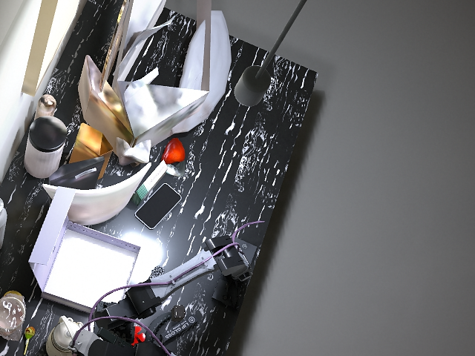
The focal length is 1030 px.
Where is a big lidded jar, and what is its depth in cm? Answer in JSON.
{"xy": [41, 159], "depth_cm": 296.2}
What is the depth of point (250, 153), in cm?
330.0
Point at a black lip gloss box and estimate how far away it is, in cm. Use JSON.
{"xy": [167, 336], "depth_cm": 298.8}
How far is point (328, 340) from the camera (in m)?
3.617
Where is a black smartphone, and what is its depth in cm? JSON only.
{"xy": [162, 202], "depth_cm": 315.2}
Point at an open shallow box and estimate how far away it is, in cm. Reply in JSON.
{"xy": [56, 265], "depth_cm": 299.8}
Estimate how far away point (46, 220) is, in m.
2.750
